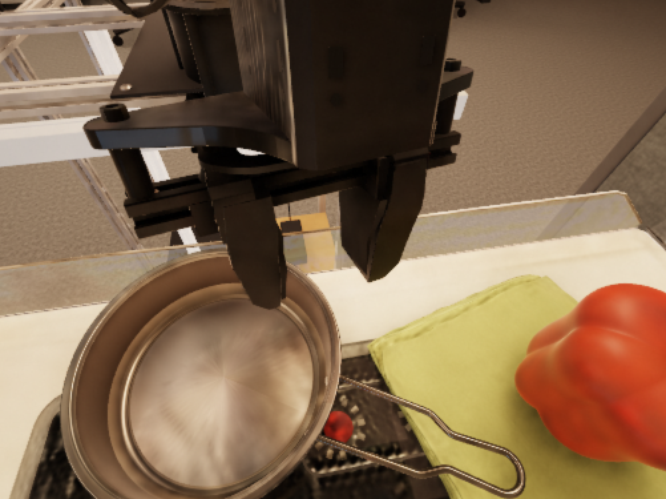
Estimate the camera's range to the red pepper at pixel <613, 401>. Use a full sentence. Along the camera's viewing axis, the red pepper at pixel <613, 401> is 9.5 cm out.
Say the depth of point <136, 451>. Use a full sentence. Point <136, 451> is at a depth of 12.5 cm.
depth of point <602, 487>
Use a full sentence. The depth at point <602, 487> is 12.4 cm.
Is it the silver pot at pixel <249, 386> or point <355, 57> that's farther from the camera? Use a full sentence. Of the silver pot at pixel <249, 386> and point <355, 57>, the camera is farther from the silver pot at pixel <249, 386>.
What is the distance between point <302, 285> and the red pepper at pixel <613, 401>, measured point to point? Use a full sentence. The direct distance between point <302, 285> and the red pepper at pixel <613, 401> works out to 10.4 cm.
What depth would a depth sensor at the camera report for point <430, 359>? Use a full sentence. Relative to the camera, point <430, 359> sits at a depth of 14.9 cm.
Say whether point <396, 442> sits closer to the lens than point <285, 465> does. No.
What's the depth of point <302, 285> in this frame? Use a full sentence. The distance between the lens and point <302, 285> is 14.5 cm.
